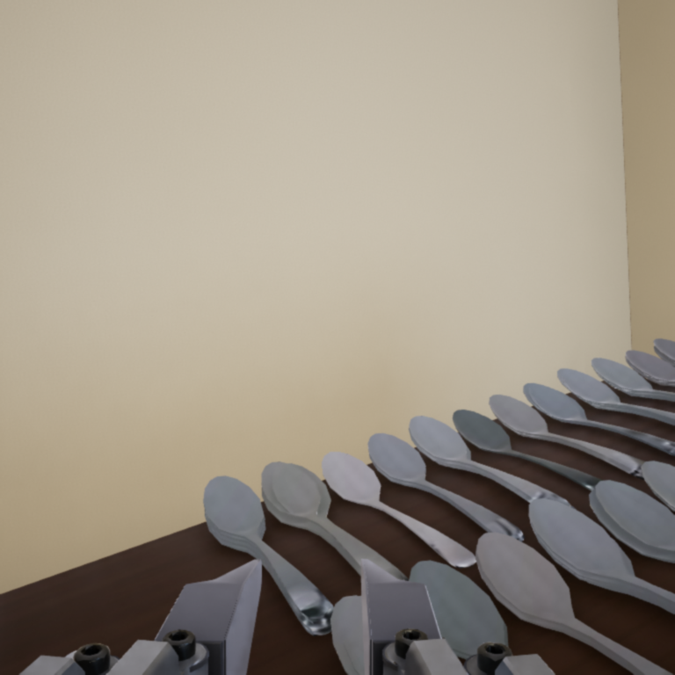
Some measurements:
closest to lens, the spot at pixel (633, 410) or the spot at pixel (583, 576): The spot at pixel (583, 576)
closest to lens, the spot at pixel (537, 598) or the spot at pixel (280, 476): The spot at pixel (537, 598)
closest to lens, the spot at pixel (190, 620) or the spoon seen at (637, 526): The spot at pixel (190, 620)
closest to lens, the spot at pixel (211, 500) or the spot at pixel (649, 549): The spot at pixel (649, 549)
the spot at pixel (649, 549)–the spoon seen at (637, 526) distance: 0.020 m
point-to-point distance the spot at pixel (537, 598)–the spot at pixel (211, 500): 0.264 m
